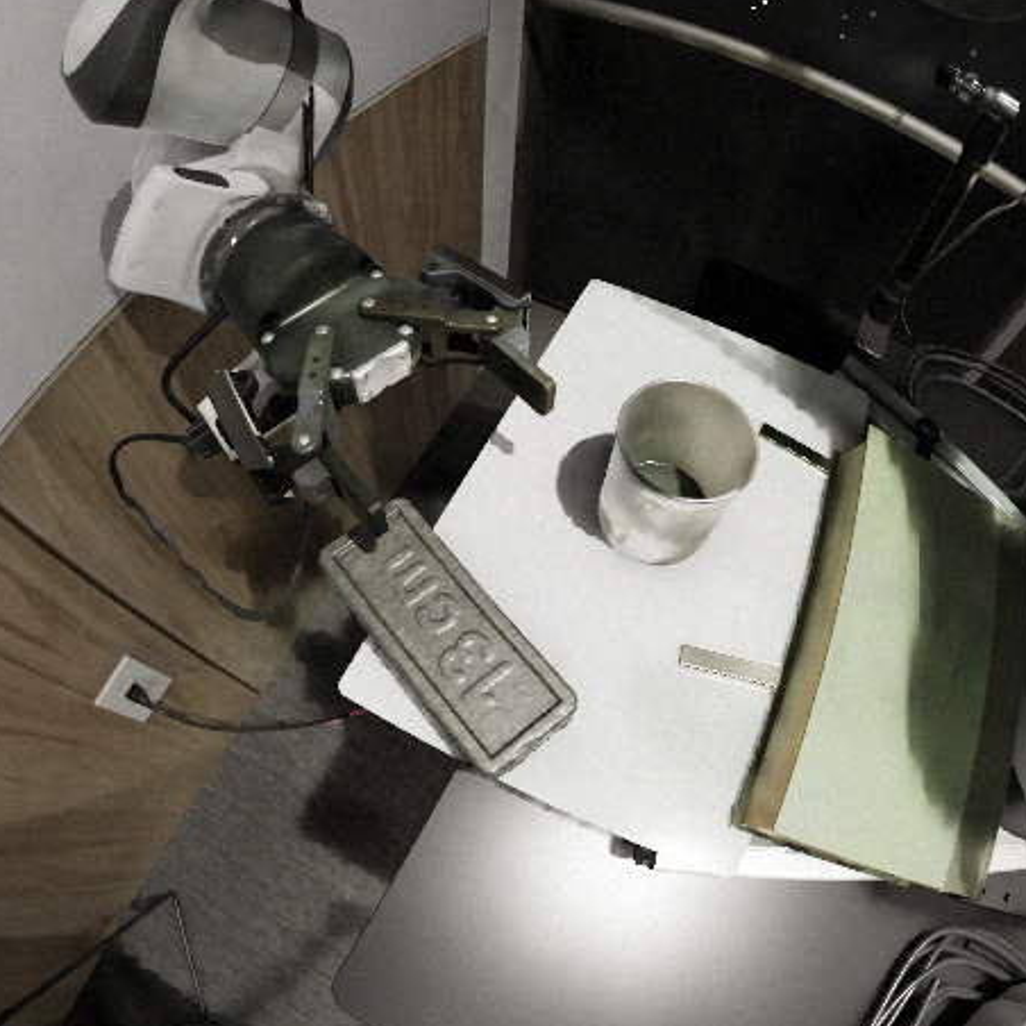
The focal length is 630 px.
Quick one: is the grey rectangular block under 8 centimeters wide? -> Yes
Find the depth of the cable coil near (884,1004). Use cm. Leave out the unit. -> 22.5
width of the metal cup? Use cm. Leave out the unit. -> 5.8
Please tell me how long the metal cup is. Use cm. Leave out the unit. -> 8.8
